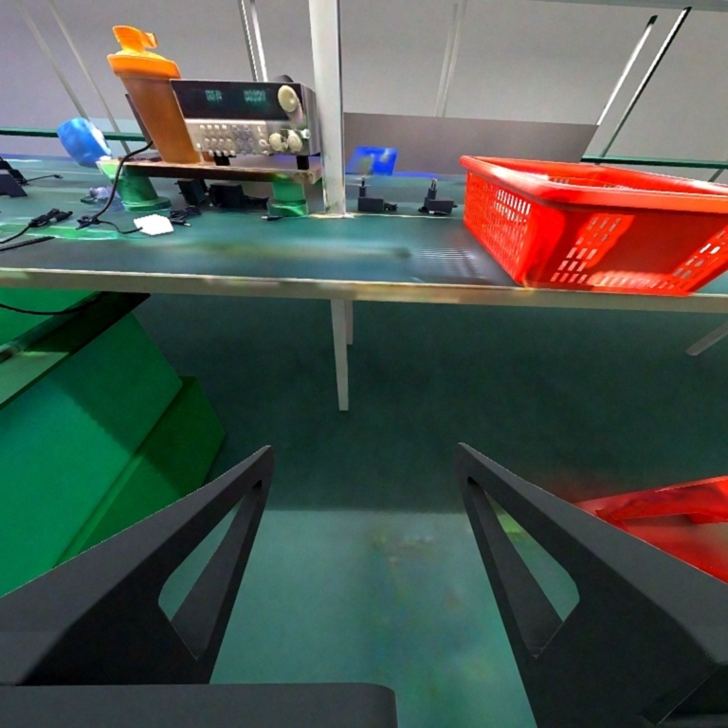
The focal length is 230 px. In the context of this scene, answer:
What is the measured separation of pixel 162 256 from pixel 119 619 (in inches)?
16.78

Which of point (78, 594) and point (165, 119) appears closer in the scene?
point (78, 594)

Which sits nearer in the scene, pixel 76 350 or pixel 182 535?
pixel 182 535

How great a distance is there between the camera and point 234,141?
16.60 inches

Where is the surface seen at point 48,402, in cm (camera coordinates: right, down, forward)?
(-55.5, 6.8, 39.9)

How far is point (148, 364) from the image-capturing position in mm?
589

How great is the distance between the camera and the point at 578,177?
44.8cm

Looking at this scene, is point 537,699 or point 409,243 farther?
point 409,243

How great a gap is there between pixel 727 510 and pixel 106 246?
1.250m

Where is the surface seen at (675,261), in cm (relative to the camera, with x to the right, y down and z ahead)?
(35.2, -11.6, 25.6)

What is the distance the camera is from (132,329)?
541mm

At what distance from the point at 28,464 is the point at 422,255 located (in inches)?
29.01

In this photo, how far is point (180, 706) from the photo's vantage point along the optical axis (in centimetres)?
3.0

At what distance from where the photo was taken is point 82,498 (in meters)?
0.459

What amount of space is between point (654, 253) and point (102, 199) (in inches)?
35.67

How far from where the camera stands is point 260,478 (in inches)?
3.81

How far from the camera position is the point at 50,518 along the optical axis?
41.0 cm
